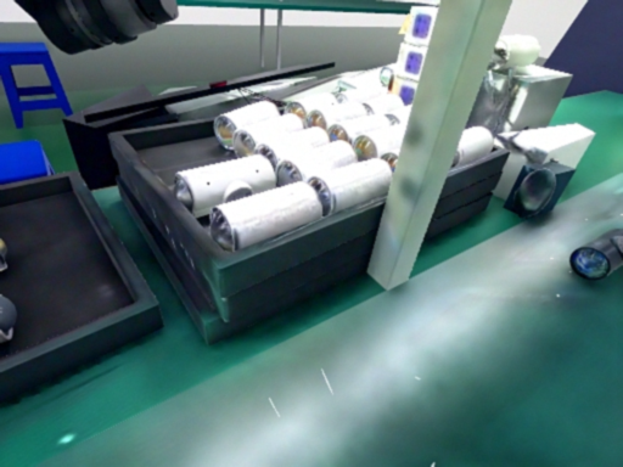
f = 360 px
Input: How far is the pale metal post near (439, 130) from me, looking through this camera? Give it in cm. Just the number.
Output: 32.6
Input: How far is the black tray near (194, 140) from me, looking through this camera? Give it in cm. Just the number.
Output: 57.0
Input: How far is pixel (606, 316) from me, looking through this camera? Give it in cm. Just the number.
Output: 45.6
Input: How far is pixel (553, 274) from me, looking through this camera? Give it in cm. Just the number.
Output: 51.4
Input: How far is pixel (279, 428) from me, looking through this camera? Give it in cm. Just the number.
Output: 30.9
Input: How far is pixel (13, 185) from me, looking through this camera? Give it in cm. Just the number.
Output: 50.4
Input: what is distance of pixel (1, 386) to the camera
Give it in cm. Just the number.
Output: 29.5
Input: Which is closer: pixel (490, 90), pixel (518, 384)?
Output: pixel (518, 384)
